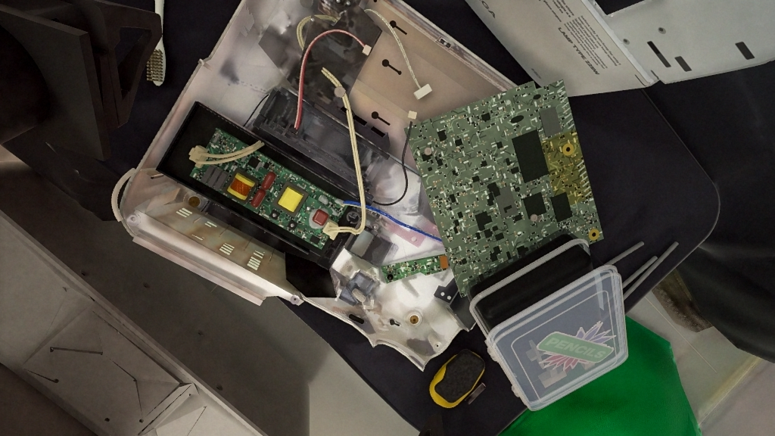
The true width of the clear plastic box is 11.0 cm.
